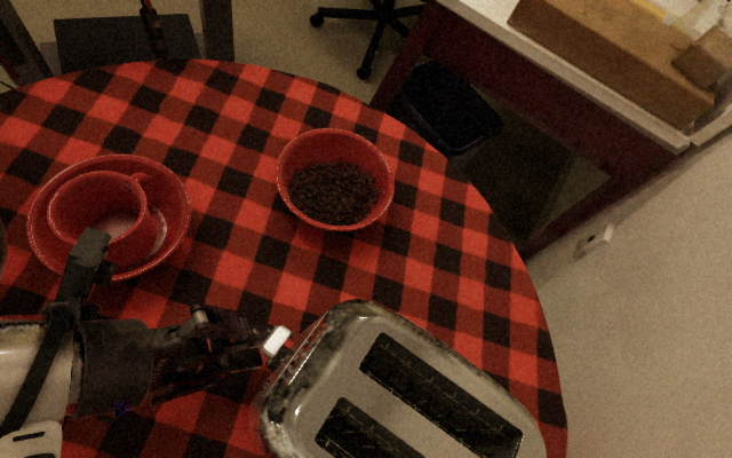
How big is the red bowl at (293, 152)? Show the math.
Physical span: about 16.2 cm
Edge pixels: (275, 179), (394, 179)
Span in pixels = 394 - 275 = 119 px
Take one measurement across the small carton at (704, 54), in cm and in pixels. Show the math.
Physical span: about 8.5 cm
Edge pixels: (694, 42), (723, 75)
Span in pixels = sqrt((723 - 694)^2 + (75 - 42)^2) = 44 px
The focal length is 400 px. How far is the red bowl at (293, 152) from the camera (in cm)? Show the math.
Depth = focal length * physical span / span in pixels = 400 * 16.2 / 119 = 54.5 cm
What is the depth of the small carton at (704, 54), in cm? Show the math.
Depth = focal length * physical span / span in pixels = 400 * 8.5 / 44 = 77.3 cm
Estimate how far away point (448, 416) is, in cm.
36.4
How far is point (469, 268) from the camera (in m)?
0.59
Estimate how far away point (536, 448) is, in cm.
31.3
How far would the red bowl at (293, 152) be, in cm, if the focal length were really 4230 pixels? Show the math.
Depth = focal length * physical span / span in pixels = 4230 * 16.2 / 119 = 575.8 cm
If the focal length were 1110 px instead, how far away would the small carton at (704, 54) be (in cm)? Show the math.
Depth = focal length * physical span / span in pixels = 1110 * 8.5 / 44 = 214.4 cm
